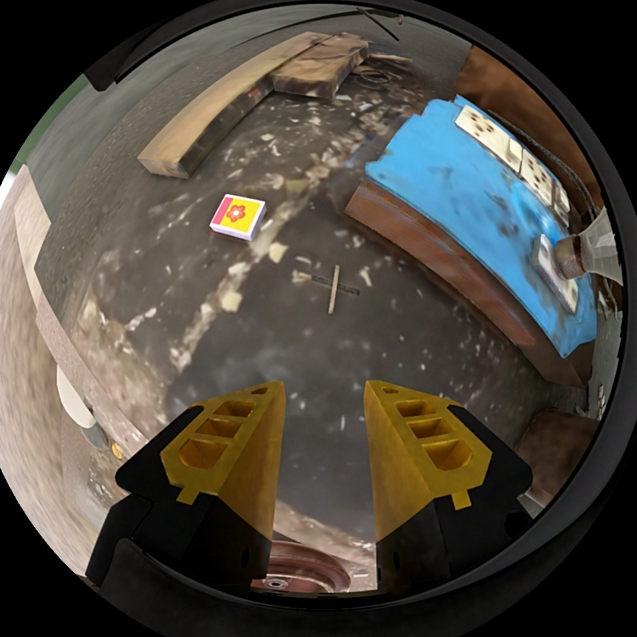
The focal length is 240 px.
Prompt: In this image, which is closer: the wooden plank at (x=162, y=156) or the spot at pixel (x=420, y=167)?
1: the spot at pixel (x=420, y=167)
2: the wooden plank at (x=162, y=156)
Response: 1

Prompt: Identify the one closer to the camera: the yellow pink matchbox at (x=230, y=219) or the spot at pixel (x=269, y=399).
1: the spot at pixel (x=269, y=399)
2: the yellow pink matchbox at (x=230, y=219)
Response: 1

Prompt: hey which is further back, the blue-topped rectangular block at (x=488, y=241) or the spot at pixel (x=270, y=66)
1: the spot at pixel (x=270, y=66)
2: the blue-topped rectangular block at (x=488, y=241)
Response: 1

Prompt: What's the length of the vector from the blue-topped rectangular block at (x=488, y=241) to the spot at pixel (x=420, y=167)?
1: 5.7 cm
2: 4.0 cm
Response: 1

Prompt: What's the camera's distance to the spot at pixel (x=241, y=107)?
1: 27.5 cm
2: 15.9 cm
3: 9.2 cm
4: 5.3 cm
Response: 2

Prompt: The spot at pixel (x=286, y=572) is how far from the camera?
1: 19.9 cm
2: 13.6 cm
Response: 2

Prompt: i need the depth for the spot at pixel (x=391, y=186)
1: 22.8 cm
2: 15.5 cm
3: 10.6 cm
Response: 3

Prompt: In this picture, how far from the camera is the spot at pixel (x=482, y=245)?
1: 5.5 cm
2: 2.9 cm
3: 10.5 cm
4: 19.9 cm
Response: 3

